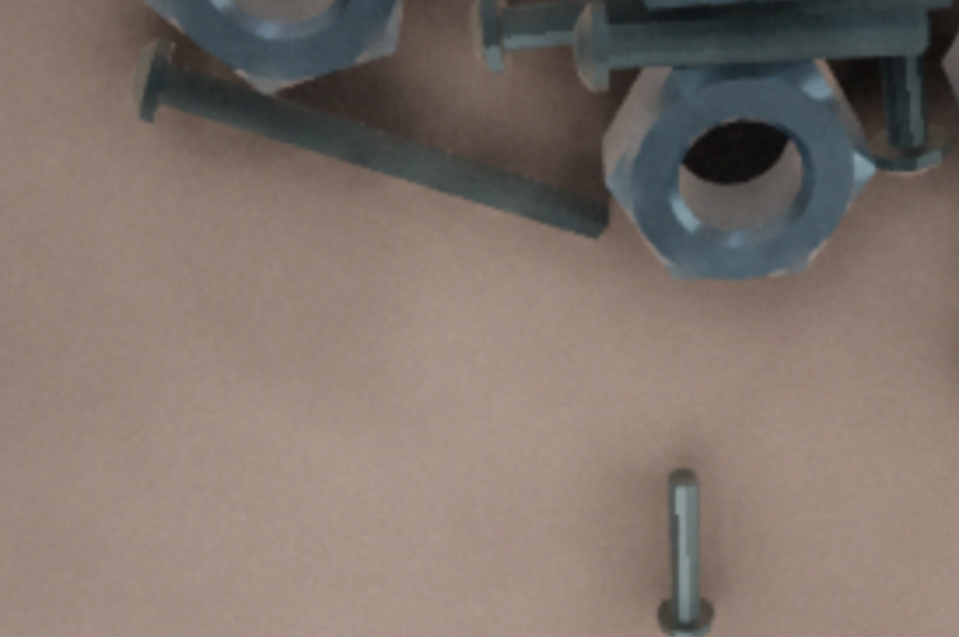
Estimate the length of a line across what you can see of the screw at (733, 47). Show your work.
Real span: about 2.5 cm
Edges: (574, 47), (926, 47)
Span in the image = 926 - 574 = 352 px
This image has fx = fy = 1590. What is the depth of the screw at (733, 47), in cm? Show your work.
Distance = focal length * real span / span in the image = 1590 * 2.5 / 352 = 11.3 cm
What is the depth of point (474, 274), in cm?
13.6
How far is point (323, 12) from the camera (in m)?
0.111
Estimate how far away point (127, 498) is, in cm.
15.2
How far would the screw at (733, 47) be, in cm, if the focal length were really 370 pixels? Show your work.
Distance = focal length * real span / span in the image = 370 * 2.5 / 352 = 2.6 cm
